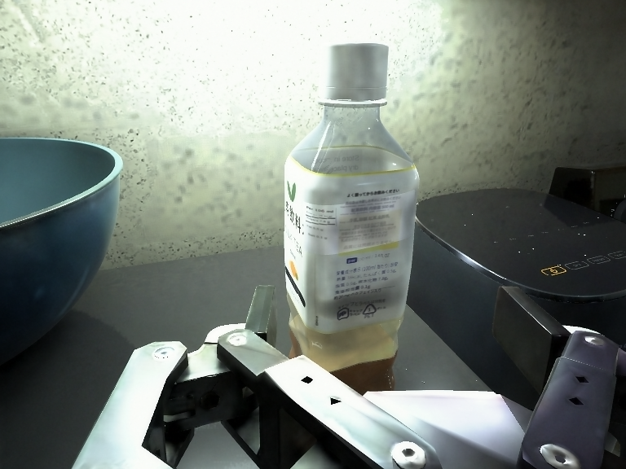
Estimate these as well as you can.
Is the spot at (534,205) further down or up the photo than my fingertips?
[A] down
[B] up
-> B
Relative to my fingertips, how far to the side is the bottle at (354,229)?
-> left by 0.9 cm
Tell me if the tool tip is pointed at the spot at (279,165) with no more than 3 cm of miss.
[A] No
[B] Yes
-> A
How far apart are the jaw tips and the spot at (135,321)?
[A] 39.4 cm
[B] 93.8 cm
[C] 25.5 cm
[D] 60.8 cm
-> C
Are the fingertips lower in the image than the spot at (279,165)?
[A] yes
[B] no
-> A
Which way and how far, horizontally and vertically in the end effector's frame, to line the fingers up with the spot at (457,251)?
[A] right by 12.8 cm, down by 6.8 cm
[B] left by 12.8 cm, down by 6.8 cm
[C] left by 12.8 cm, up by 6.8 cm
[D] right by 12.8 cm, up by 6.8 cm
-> A
